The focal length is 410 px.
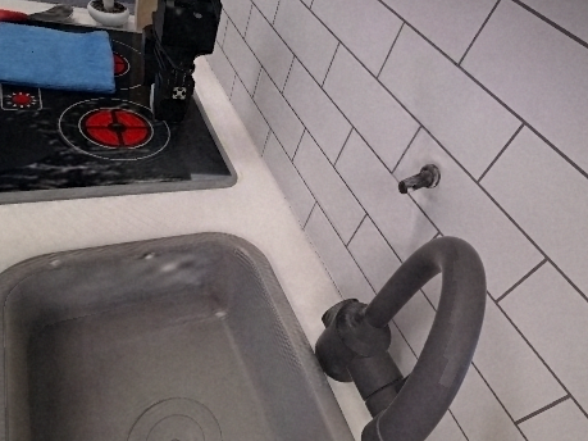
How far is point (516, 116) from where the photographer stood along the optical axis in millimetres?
189

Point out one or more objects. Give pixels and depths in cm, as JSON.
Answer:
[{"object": "blue cloth", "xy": [14, 53], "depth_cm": 38.6}]

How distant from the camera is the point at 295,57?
344mm

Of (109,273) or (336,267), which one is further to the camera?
(336,267)

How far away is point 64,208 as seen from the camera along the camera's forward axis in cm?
30.2

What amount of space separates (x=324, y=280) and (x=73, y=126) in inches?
9.93

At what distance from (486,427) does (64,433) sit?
10.03 inches

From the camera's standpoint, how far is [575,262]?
0.175 meters

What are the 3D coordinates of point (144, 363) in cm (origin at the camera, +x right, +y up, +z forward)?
(-11.1, -10.6, 30.9)

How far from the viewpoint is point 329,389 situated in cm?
26.6

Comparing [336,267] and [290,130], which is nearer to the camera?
[336,267]

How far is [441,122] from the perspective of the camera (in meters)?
0.226

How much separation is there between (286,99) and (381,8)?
0.421 feet

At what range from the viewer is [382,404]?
0.777 feet

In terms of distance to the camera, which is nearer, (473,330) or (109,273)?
(473,330)

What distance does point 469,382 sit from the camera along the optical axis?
9.07 inches

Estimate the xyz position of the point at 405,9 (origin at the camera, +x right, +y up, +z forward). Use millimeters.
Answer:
(66, 124, 239)

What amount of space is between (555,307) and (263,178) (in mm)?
269
